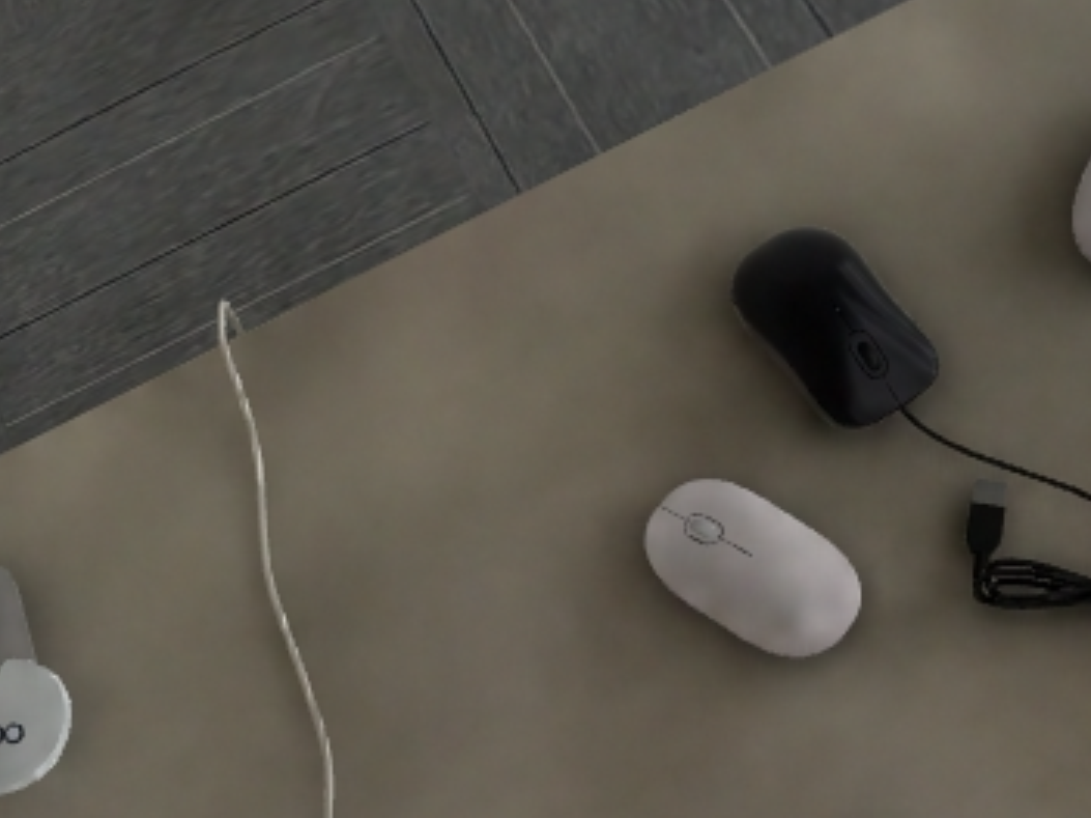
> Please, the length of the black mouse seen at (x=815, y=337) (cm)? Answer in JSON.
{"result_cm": 9.9}
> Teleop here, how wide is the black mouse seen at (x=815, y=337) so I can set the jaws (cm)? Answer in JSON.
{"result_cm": 5.7}
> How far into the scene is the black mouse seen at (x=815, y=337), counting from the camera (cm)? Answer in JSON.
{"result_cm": 86.0}
